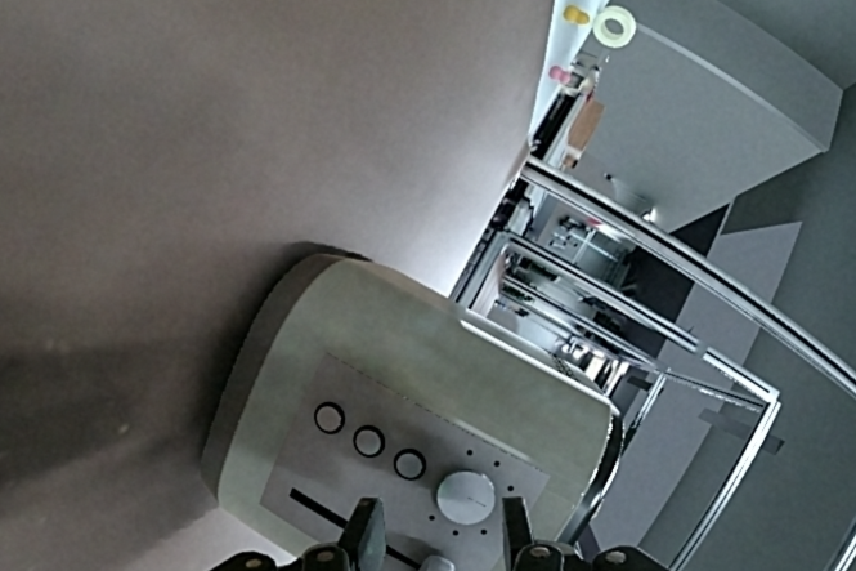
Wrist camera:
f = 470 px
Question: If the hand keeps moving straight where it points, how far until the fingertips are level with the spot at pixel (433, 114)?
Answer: 14.8 cm more.

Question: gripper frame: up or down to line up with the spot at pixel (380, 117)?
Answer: In the tool frame, pointing straight at the spot at pixel (380, 117) requires the gripper to move up.

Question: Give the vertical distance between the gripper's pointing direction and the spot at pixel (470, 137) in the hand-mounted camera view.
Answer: Estimate: 23.0 cm up.

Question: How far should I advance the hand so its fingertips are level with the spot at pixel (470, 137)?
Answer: About 27.2 cm along the axis.

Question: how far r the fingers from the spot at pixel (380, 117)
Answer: The spot at pixel (380, 117) is 19.4 cm away.

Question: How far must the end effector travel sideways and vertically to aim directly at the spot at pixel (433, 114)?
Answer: 1.6 cm to the left and 20.2 cm up, then it's aligned.

